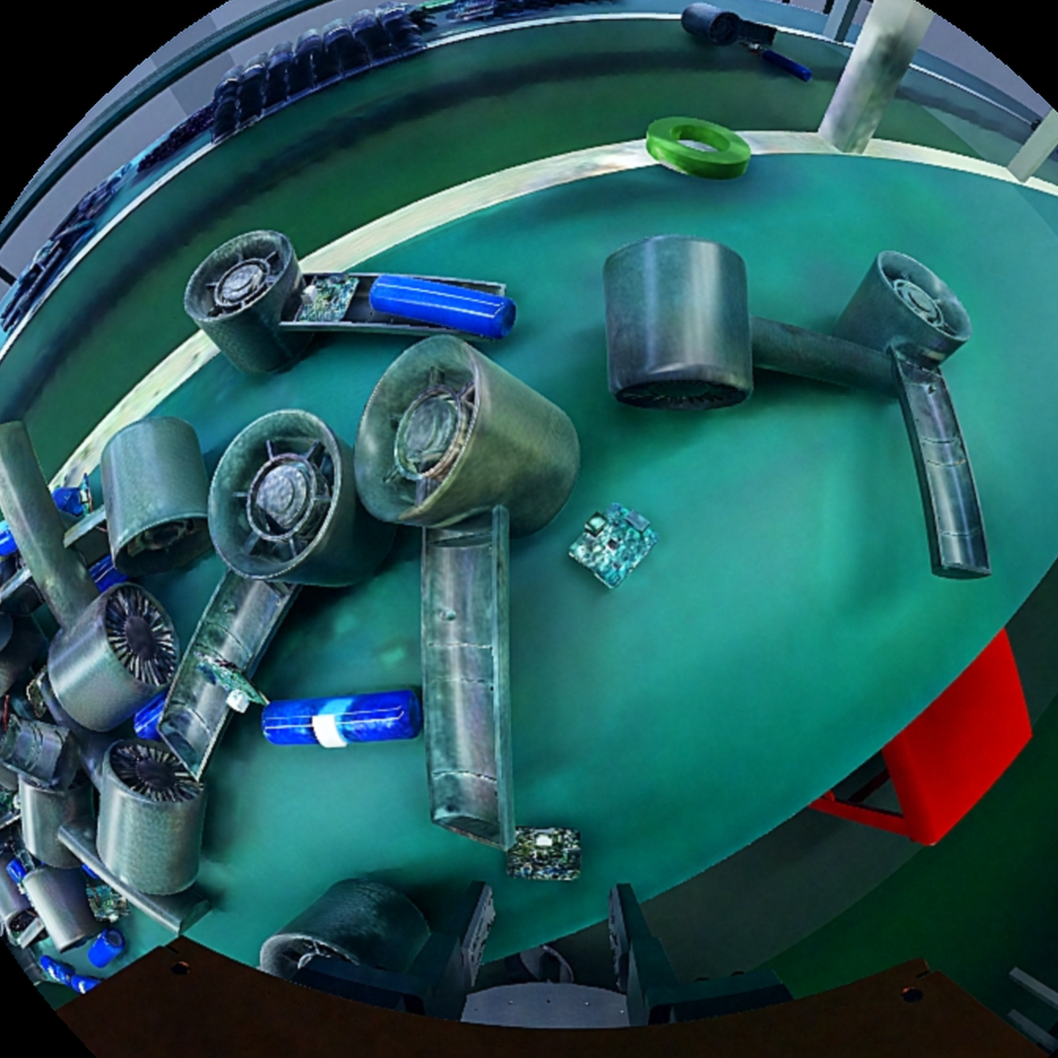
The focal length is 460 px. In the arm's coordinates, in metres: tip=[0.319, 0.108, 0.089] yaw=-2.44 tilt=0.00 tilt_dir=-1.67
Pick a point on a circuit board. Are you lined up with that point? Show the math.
Circuit board: at (527, 852)
Going straight down, the gripper lands at: (553, 879)
Error right in the picture ≈ -0.010 m
Error up in the picture ≈ 0.012 m
Picture right, in the arm's axes = (cos(yaw), sin(yaw)) = (cos(-2.44), sin(-2.44)) = (-0.764, -0.645)
Picture up, in the arm's axes = (-sin(yaw), cos(yaw)) = (0.645, -0.764)
Move = error right · picture right + error up · picture up = -0.010 · (-0.764, -0.645) + 0.012 · (0.645, -0.764) = (0.015, -0.003) m
Goal = tip + move = (0.319, 0.108) + (0.015, -0.003) = (0.334, 0.105) m
Length of the move = √(0.015² + (-0.003)²) = 0.015 m
Lined up (within 0.02 m)? 0.015 < 0.02, so yes
